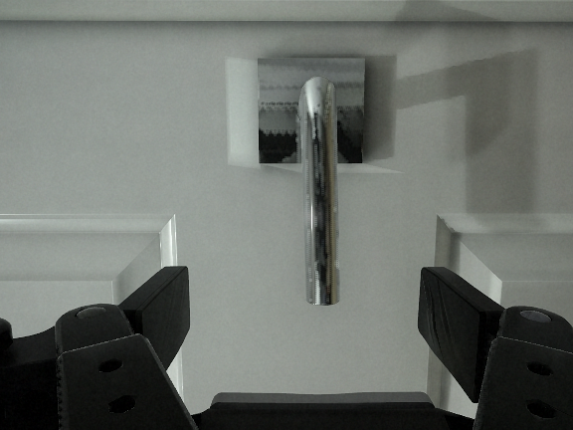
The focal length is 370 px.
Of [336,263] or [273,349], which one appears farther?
[273,349]

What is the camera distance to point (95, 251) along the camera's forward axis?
10.39 inches

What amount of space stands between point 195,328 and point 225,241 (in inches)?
2.63

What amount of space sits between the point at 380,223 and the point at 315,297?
0.09 metres

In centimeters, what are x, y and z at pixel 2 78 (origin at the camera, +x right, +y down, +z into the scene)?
(-18.0, -8.7, 23.7)

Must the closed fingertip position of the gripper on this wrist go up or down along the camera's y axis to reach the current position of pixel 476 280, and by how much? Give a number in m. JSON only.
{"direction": "down", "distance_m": 0.022}

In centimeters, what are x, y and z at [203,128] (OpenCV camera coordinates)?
(-5.4, -5.6, 24.1)

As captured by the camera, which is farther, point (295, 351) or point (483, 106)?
point (295, 351)

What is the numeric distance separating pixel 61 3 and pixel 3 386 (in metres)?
0.22

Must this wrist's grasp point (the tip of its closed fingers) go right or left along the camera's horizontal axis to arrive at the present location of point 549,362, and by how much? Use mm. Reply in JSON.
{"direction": "right", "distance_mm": 28}

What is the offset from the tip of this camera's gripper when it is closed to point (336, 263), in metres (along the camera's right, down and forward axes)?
(0.020, 0.000, 0.061)

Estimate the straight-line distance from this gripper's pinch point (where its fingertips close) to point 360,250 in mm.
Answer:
133

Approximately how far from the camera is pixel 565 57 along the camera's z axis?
0.23 m

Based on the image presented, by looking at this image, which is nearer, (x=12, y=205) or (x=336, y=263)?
(x=336, y=263)

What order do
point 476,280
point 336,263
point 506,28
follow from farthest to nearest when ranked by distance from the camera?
point 476,280 → point 506,28 → point 336,263

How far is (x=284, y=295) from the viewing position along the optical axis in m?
0.26

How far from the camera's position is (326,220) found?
182mm

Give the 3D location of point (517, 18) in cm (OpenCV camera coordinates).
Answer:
(14.1, -11.9, 22.3)

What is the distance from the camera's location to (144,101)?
0.784ft

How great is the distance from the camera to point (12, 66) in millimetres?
236

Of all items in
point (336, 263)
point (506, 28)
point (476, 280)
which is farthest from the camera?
point (476, 280)

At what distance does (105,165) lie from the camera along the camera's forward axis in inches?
9.65

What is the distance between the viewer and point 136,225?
257 mm

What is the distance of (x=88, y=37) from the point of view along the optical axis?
0.23m

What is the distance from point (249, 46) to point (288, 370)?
0.727 feet

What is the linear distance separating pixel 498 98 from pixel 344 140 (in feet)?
0.34

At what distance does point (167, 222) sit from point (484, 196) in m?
0.21
